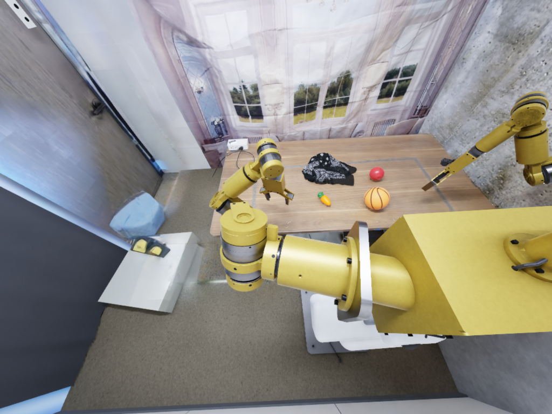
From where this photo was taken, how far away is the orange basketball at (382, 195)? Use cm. approx. 86.3 centimetres
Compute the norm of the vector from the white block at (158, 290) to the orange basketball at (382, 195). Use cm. approx. 168.8 centimetres
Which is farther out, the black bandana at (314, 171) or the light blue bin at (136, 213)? the light blue bin
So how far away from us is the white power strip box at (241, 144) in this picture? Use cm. approx. 124.2 centimetres
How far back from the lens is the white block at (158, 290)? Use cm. approx. 139.8 centimetres
